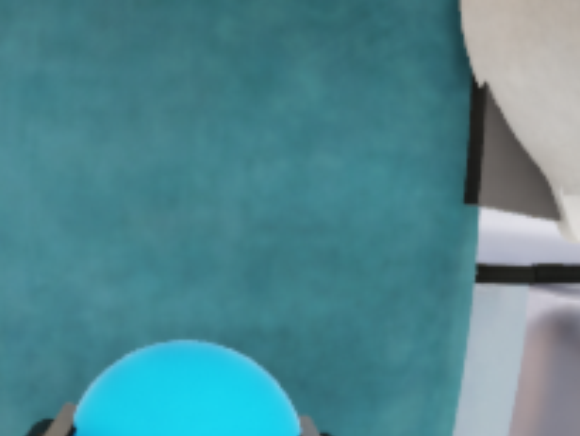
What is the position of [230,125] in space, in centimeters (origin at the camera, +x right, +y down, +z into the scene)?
(-2.1, -3.4, 20.8)

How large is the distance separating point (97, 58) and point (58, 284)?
0.280 feet

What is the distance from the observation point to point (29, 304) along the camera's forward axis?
19.0 centimetres

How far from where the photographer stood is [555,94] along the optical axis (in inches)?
7.83

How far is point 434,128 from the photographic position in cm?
23.0

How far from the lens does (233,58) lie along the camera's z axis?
0.208 meters

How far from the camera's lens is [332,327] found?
0.723ft

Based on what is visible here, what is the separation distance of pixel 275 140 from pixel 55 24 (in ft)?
0.308

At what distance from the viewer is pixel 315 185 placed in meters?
0.217

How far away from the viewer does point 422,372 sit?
0.232 m

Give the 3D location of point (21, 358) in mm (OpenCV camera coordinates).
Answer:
(-100, 51, 189)

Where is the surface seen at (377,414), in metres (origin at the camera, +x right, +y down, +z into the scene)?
(0.039, 0.081, 0.227)

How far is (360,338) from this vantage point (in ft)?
0.734

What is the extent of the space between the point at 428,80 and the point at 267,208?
8.8 cm

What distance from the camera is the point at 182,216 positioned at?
0.669 feet
